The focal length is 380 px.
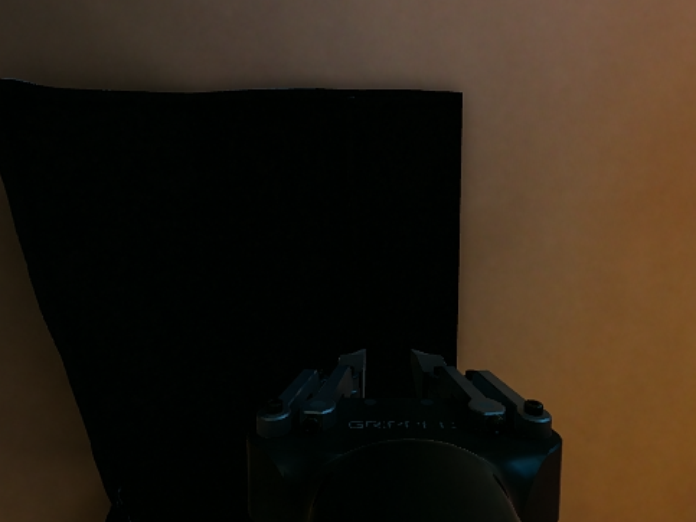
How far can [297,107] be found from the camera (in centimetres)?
20.3

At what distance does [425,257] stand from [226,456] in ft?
0.58

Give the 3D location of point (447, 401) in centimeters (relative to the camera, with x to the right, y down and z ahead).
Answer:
(3.6, 5.0, 13.2)

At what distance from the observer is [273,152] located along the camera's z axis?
207 mm

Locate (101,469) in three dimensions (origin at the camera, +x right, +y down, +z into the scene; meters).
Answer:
(-0.118, 0.100, 0.189)

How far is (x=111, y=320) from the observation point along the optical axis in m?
0.18

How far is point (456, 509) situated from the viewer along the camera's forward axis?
0.06 meters

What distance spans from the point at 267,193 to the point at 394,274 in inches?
3.66

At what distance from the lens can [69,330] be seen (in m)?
0.17

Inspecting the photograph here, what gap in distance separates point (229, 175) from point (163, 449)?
0.15m

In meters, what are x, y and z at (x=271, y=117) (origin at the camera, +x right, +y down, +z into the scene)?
(-0.039, -0.075, 0.201)

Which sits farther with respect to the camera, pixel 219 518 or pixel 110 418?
pixel 219 518

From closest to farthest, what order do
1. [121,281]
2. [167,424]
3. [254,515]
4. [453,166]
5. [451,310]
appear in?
[254,515], [121,281], [167,424], [453,166], [451,310]

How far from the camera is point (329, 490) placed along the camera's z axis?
81 mm

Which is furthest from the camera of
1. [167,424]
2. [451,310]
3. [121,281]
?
[451,310]

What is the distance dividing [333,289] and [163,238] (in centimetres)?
9.8

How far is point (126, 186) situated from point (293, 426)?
132mm

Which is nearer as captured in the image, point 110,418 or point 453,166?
point 110,418

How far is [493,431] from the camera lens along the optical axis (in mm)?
106

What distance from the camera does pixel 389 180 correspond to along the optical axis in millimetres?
226

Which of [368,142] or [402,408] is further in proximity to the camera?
[368,142]

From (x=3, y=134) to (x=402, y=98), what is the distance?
0.18m

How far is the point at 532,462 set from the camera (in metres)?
0.10
